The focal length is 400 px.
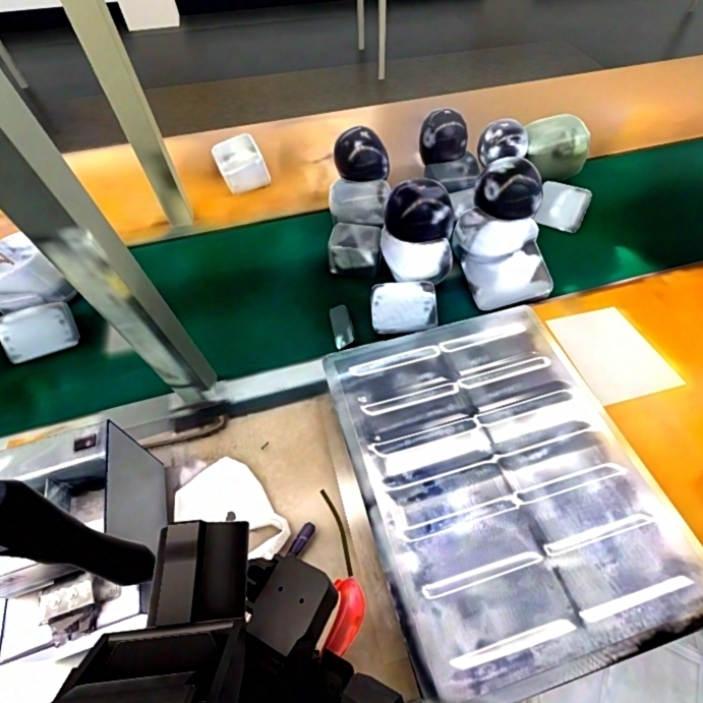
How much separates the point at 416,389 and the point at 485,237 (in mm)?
326

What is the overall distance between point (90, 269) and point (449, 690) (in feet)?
1.702

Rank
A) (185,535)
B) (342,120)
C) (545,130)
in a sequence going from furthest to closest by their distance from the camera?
(342,120), (545,130), (185,535)

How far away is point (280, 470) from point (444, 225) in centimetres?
46.4

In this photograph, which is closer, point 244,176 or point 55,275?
point 55,275

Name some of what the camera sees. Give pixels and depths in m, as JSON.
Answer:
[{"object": "white box", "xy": [241, 154], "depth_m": 0.891}]

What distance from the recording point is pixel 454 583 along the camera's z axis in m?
0.419

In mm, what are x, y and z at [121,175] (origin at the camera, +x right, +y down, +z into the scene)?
(-555, -425, 997)

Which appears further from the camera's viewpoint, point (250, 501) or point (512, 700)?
point (250, 501)

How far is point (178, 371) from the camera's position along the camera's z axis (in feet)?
1.824

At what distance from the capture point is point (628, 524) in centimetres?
44.2

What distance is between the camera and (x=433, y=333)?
1.993ft

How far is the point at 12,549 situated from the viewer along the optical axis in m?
0.262

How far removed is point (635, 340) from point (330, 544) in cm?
58.6

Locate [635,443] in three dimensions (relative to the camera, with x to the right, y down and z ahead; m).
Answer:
(0.403, 0.130, 0.555)

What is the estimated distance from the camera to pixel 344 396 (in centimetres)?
54.9

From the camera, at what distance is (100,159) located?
3.424 feet

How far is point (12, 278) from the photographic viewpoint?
0.675m
